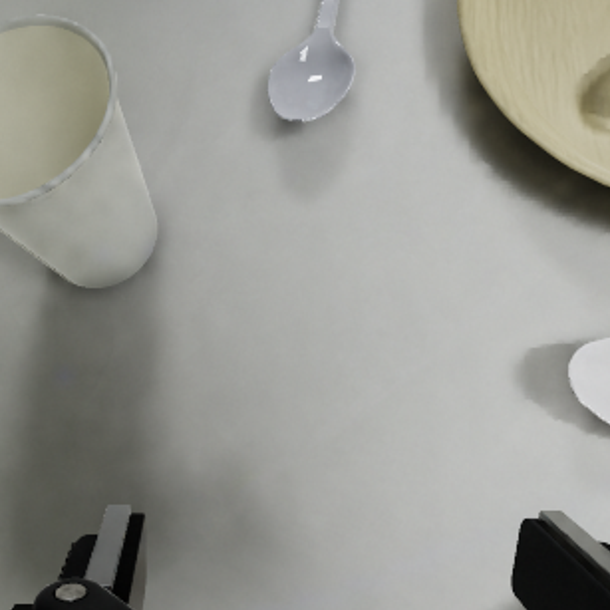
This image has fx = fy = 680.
Query: Estimate the camera's range to the white cup at (2, 88). Answer in millimeters. Tell me briefly.
Result: 268 mm or so.
Query: Depth to the surface at (571, 128), please. Answer in millimeters. Tell me briefly.
Result: Close to 310 mm.
Query: Between the surface at (80, 239) and the surface at (585, 126), which is further from where the shot was taken? Tell me briefly.
Result: I'd go with the surface at (585, 126).
Query: What's the distance from my viewpoint to the surface at (96, 40) in millimeters? Tell me briefly.
Result: The surface at (96, 40) sits about 243 mm away.
Query: The surface at (36, 253) is how far from the camera in millimeters? Tell me briefly.
Result: The camera is 269 mm from the surface at (36, 253).
